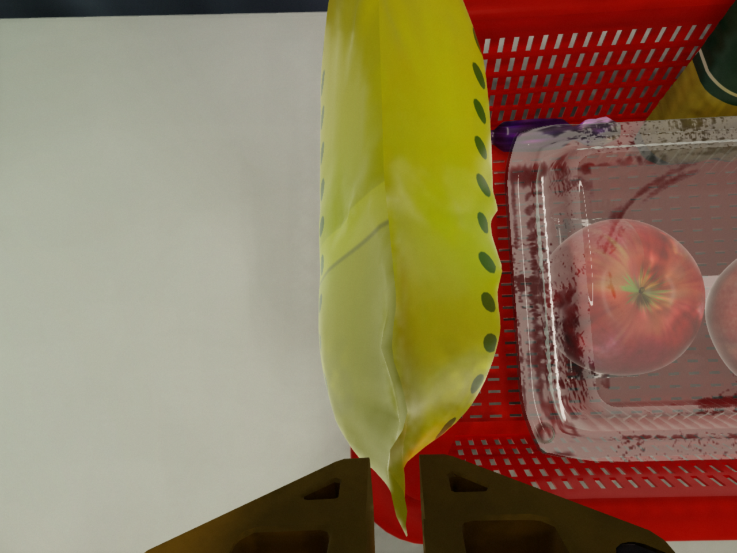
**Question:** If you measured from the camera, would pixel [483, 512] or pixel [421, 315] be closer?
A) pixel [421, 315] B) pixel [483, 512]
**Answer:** B

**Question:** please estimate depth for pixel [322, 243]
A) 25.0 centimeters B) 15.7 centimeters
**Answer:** B

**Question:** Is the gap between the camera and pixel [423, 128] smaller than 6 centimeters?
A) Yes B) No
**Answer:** B

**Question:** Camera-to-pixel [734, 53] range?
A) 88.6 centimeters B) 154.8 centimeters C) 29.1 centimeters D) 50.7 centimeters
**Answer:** C

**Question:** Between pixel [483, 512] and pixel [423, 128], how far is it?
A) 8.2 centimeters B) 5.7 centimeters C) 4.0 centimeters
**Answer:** A

